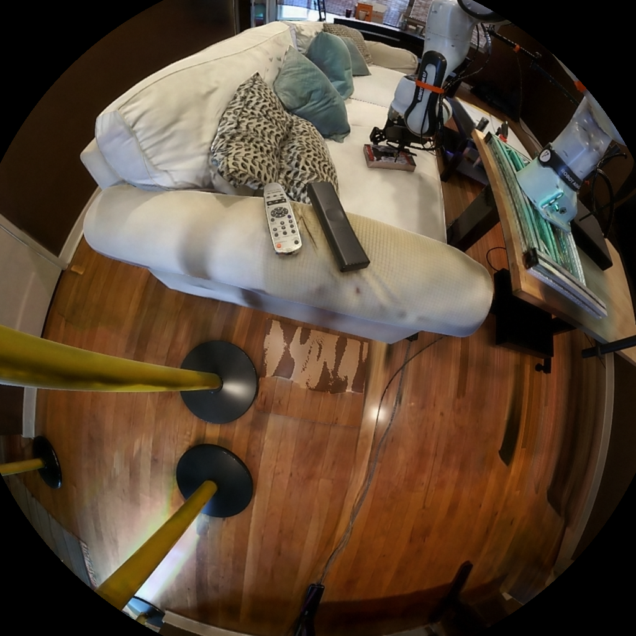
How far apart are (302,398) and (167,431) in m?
0.637

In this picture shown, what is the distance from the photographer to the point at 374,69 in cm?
107.0

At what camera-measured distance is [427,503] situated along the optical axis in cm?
86.6

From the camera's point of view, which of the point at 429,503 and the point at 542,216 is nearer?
the point at 542,216

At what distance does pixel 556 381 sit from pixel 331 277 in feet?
6.243

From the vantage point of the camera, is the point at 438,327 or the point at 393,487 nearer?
the point at 438,327

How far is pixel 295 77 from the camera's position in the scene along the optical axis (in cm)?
53.1

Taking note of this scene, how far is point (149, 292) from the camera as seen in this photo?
3.304 ft

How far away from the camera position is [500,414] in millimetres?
1012

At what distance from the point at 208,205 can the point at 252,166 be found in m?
0.115

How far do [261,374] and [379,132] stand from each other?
1005 millimetres

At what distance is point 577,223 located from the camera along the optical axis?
1.230 feet

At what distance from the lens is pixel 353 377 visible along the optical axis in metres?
0.975

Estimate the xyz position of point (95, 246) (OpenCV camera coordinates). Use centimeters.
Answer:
(-57.3, -18.5, 42.3)

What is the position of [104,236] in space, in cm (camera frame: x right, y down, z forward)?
(-50.7, -19.3, 39.6)

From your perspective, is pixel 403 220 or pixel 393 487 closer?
pixel 403 220

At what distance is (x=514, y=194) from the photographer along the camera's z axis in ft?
1.283
